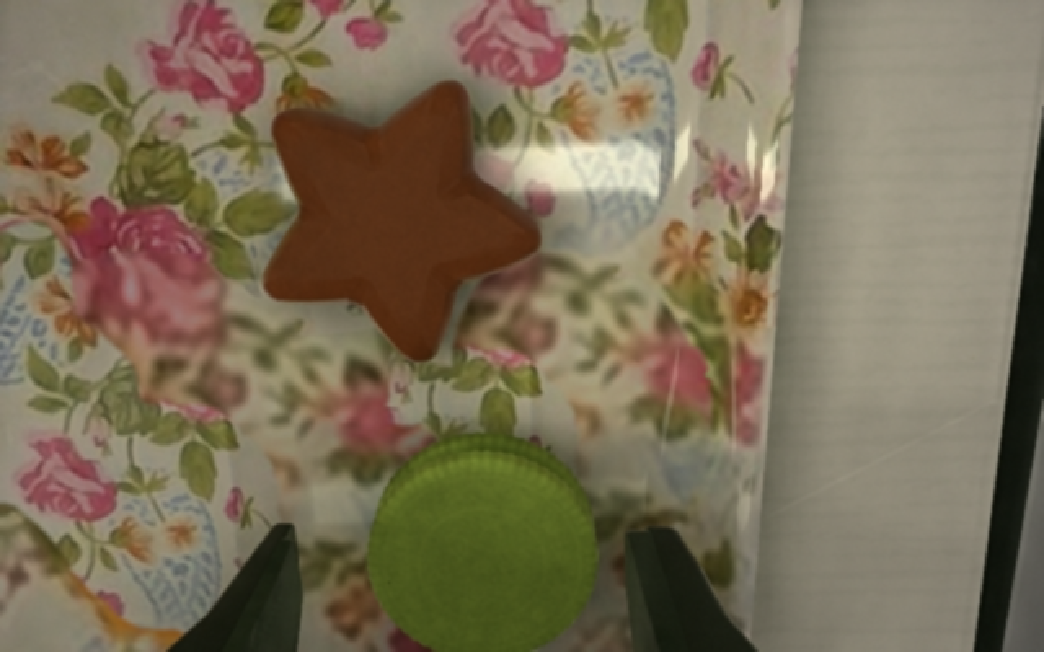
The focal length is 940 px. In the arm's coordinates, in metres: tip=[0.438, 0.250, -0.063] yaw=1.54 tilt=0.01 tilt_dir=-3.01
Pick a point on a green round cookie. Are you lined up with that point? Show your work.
Green round cookie: pixel (483, 559)
Where the gripper would land: (473, 575)
Gap right in the image ≈ 0.002 m
Gap up in the image ≈ 0.003 m
Image right, in the arm's axes = (cos(yaw), sin(yaw)) = (cos(1.54), sin(1.54)) = (0.031, 1.000)
Image up, in the arm's axes = (-sin(yaw), cos(yaw)) = (-1.000, 0.031)
Move = gap right * image right + gap up * image up = 0.002 * (0.031, 1.000) + 0.003 * (-1.000, 0.031) = (-0.003, 0.002) m
Target = tip + move = (0.438, 0.250) + (-0.003, 0.002) = (0.435, 0.252) m
Length of the move = sqrt((-0.003)^2 + 0.002^2) = 0.004 m
Lined up (within 0.02 m)? 0.004 < 0.02, so yes
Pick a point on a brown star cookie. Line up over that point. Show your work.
Brown star cookie: pixel (380, 212)
Where the gripper would land: (473, 575)
Gap right in the image ≈ -0.015 m
Gap up in the image ≈ 0.070 m
Image right, in the arm's axes = (cos(yaw), sin(yaw)) = (cos(1.54), sin(1.54)) = (0.031, 1.000)
Image up, in the arm's axes = (-sin(yaw), cos(yaw)) = (-1.000, 0.031)
Move = gap right * image right + gap up * image up = -0.015 * (0.031, 1.000) + 0.070 * (-1.000, 0.031) = (-0.070, -0.013) m
Target = tip + move = (0.438, 0.250) + (-0.070, -0.013) = (0.368, 0.237) m
Length of the move = sqrt((-0.070)^2 + (-0.013)^2) = 0.071 m
Lined up to begin with (within 0.02 m)? 0.071 >= 0.02, so no
